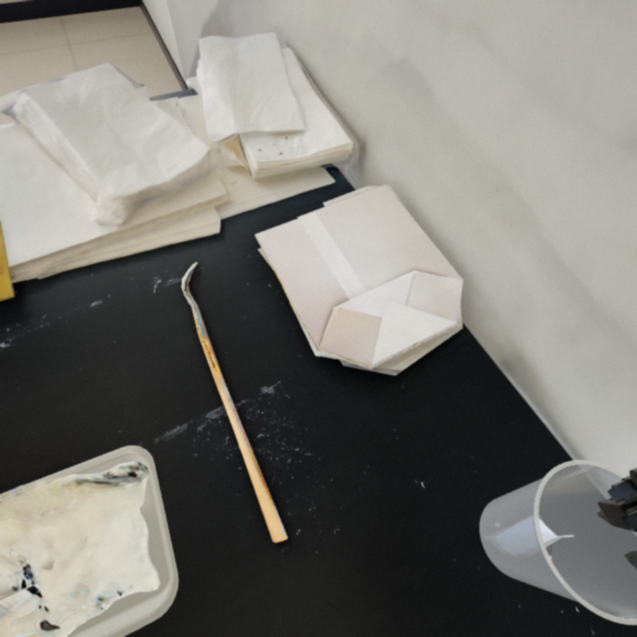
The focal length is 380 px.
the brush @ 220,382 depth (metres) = 0.36
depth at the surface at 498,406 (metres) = 0.37
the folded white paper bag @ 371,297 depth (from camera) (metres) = 0.39
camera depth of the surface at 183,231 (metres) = 0.45
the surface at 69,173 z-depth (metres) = 0.47
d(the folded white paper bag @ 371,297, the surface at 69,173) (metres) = 0.41
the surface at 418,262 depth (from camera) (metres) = 0.41
